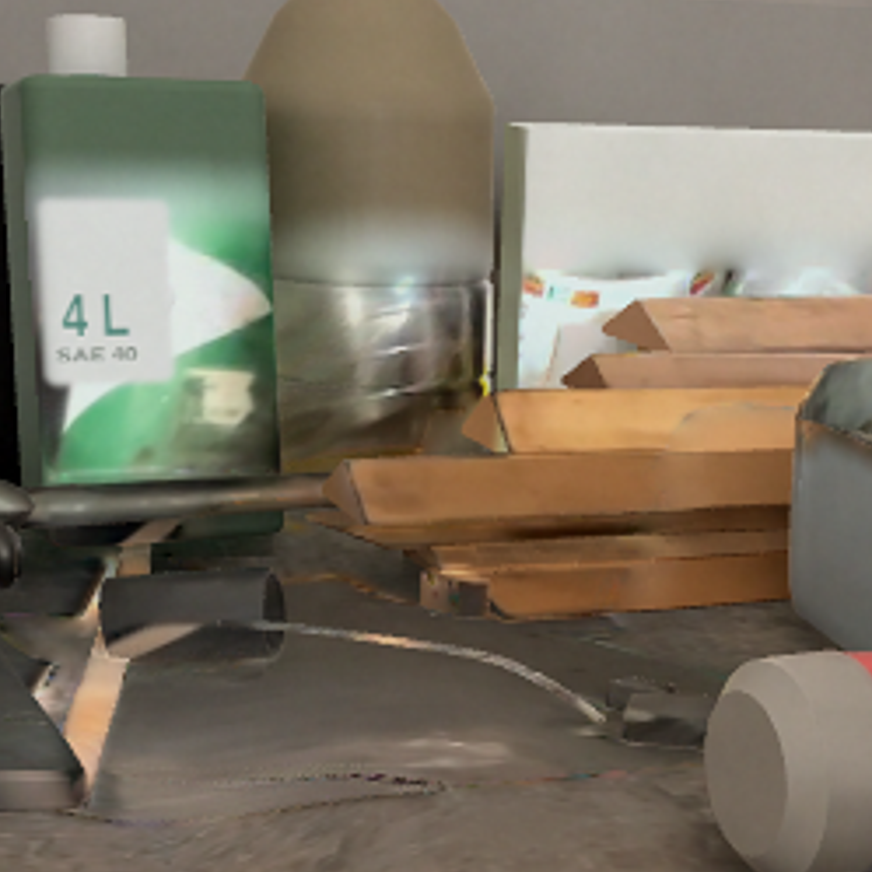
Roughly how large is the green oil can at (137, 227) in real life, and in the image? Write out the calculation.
True size ≈ 17.3 cm
Opposite edges: (131, 77), (149, 478)
Apparent size = √((149 - 131)² + (478 - 77)²) = 401 px
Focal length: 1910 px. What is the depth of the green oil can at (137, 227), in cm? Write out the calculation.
Depth = focal length · true size / apparent size = 1910 · 17.3 / 401 = 82.4 cm
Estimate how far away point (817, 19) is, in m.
1.13
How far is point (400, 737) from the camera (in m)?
0.66
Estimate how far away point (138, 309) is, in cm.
83.9
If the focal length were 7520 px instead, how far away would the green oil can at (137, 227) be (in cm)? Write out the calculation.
Depth = focal length · true size / apparent size = 7520 · 17.3 / 401 = 324.4 cm
